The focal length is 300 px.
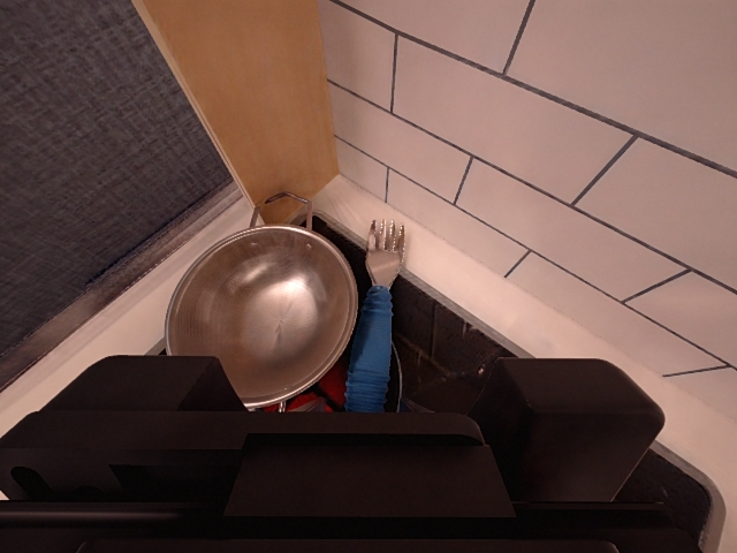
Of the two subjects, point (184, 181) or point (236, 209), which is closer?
point (236, 209)

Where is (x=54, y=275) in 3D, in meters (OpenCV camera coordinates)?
(-0.242, 0.000, 0.233)

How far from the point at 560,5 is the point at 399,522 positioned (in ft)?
0.431

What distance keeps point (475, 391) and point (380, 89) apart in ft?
0.546

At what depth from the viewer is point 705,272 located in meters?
0.117

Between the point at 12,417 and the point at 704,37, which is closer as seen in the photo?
the point at 704,37

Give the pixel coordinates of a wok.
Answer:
(287,310)

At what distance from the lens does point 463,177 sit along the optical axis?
0.526ft

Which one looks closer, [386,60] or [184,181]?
[386,60]

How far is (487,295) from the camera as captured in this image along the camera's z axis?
19.4cm

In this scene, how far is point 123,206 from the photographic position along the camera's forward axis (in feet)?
0.802

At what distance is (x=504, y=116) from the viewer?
0.123m

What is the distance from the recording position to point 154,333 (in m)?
0.185

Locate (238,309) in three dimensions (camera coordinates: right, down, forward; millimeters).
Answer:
(-79, 20, 185)

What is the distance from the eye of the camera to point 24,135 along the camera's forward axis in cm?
17.8

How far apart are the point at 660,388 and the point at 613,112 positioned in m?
0.159

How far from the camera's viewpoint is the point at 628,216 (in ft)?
0.395

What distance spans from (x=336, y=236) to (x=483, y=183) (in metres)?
0.099
